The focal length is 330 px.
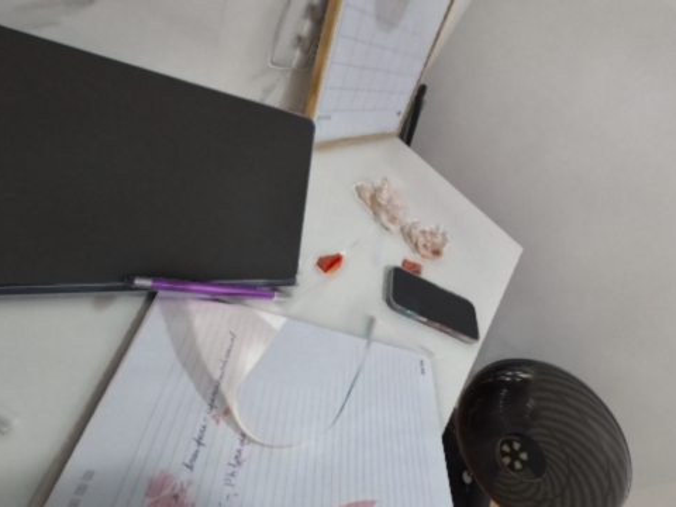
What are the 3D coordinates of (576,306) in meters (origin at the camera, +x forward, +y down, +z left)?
(0.890, 0.153, -0.696)

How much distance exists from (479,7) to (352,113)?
1.632 feet

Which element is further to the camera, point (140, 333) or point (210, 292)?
point (210, 292)

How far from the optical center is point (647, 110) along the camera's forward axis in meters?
0.663

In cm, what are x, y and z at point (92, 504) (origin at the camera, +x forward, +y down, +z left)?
(20.6, 14.2, 13.6)

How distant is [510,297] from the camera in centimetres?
100.1

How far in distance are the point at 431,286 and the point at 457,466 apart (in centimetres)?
96.5

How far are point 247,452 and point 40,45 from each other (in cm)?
30.7

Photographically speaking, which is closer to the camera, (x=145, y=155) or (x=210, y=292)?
(x=145, y=155)

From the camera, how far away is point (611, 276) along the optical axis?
2.663ft

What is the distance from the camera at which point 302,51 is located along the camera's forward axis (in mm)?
535

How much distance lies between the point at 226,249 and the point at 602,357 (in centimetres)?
109.5

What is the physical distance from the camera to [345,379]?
321mm

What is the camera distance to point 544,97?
77.1cm

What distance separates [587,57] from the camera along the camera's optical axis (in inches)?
27.38

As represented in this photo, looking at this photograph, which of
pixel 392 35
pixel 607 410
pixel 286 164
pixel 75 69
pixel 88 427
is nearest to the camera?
pixel 88 427

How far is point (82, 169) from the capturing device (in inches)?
10.44

